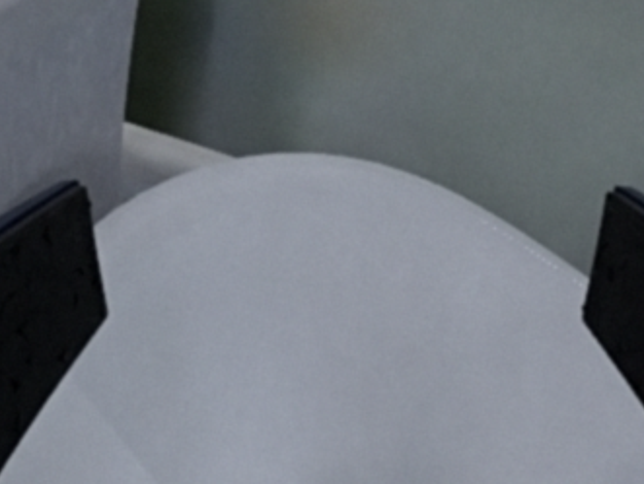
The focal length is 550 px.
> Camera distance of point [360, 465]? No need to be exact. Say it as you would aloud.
seventy-one centimetres
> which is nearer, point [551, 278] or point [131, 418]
point [131, 418]
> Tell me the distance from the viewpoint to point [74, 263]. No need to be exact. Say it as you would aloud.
eight centimetres
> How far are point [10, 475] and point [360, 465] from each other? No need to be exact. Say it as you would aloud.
fifty-seven centimetres
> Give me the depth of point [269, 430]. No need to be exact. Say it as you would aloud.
fifty-four centimetres
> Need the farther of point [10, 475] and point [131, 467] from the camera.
point [131, 467]
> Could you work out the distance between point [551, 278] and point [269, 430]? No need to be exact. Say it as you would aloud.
thirty-four centimetres
